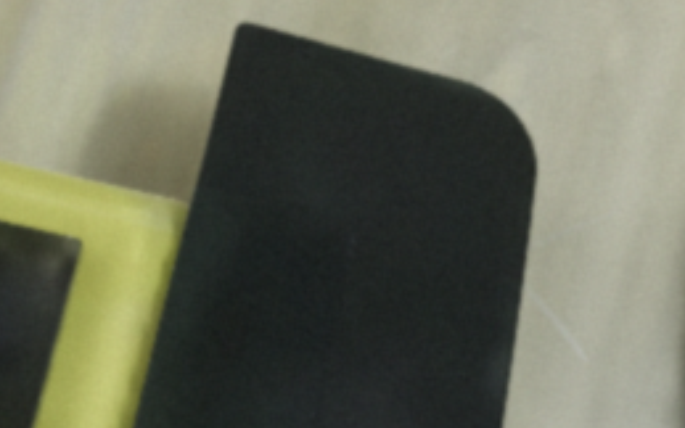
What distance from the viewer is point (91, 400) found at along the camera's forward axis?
134 mm

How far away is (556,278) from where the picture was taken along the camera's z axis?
183 mm

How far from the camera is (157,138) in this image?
0.595 feet

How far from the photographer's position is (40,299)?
0.133 m

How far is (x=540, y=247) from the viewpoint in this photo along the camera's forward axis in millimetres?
184

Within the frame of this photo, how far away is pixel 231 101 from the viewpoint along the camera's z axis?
0.483 feet

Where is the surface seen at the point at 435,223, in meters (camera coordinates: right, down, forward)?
(0.010, 0.001, 0.145)

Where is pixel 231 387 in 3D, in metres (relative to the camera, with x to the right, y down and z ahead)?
(-0.011, 0.017, 0.133)

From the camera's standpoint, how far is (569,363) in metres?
0.181

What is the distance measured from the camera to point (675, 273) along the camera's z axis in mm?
185

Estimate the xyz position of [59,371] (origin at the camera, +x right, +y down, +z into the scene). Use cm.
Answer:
(-2.9, 1.6, 13.4)

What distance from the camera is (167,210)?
0.143 meters
